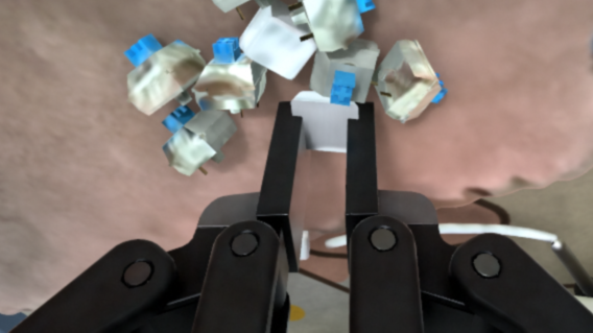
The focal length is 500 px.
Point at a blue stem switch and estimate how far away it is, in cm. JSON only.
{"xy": [405, 63], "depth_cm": 11.5}
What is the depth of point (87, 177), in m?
0.155
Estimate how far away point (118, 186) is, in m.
0.157
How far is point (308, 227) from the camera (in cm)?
17.1
